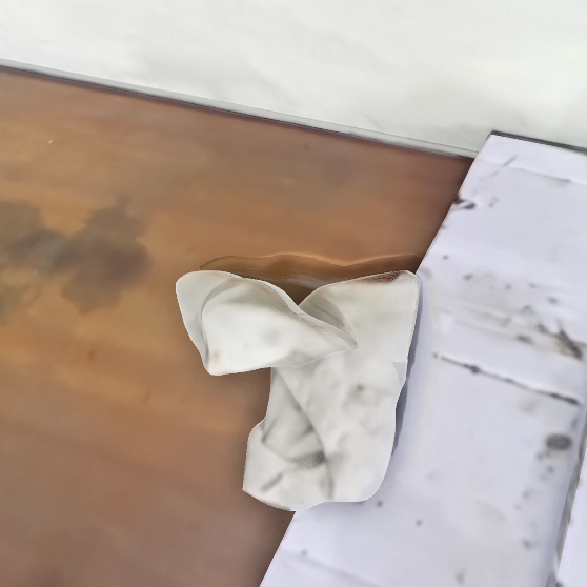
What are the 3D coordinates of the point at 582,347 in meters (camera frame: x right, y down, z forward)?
(0.109, 0.020, 0.210)

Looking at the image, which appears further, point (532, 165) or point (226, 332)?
point (532, 165)

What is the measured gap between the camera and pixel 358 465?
0.179 metres

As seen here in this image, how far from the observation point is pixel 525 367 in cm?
20.7

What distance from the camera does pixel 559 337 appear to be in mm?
213

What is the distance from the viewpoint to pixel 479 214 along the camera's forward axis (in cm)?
24.5

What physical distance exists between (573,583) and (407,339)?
89 mm

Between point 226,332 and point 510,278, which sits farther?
point 510,278

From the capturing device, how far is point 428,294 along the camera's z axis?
0.741 feet

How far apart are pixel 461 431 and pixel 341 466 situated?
4.7 centimetres

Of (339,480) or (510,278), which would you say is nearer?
(339,480)

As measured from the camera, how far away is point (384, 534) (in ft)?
0.593

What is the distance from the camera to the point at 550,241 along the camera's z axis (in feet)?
0.773

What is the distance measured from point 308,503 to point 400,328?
6.8cm

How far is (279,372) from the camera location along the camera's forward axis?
20.6 cm

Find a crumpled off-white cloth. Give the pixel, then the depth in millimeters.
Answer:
(331,389), 188 millimeters

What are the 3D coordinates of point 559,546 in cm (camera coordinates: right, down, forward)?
(8.2, 7.8, 17.1)

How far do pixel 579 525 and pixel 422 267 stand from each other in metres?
0.108
